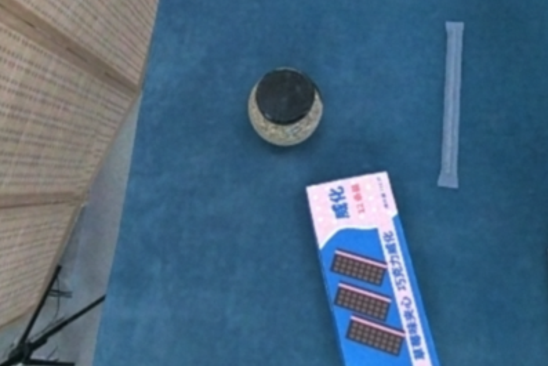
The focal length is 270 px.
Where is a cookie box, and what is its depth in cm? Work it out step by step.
Pixel: (377, 341)
Edges: (325, 288), (412, 268)
Size in the image = sqrt((412 - 325)^2 + (288 - 268)^2) = 89 px
Physical size: about 9.9 cm
Distance from the camera = focal length * physical size / size in the image = 270 * 9.9 / 89 = 30.0 cm
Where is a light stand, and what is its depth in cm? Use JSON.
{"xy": [24, 350], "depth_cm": 86.5}
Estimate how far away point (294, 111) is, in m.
0.303
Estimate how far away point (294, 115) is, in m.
0.302
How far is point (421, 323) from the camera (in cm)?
29.5
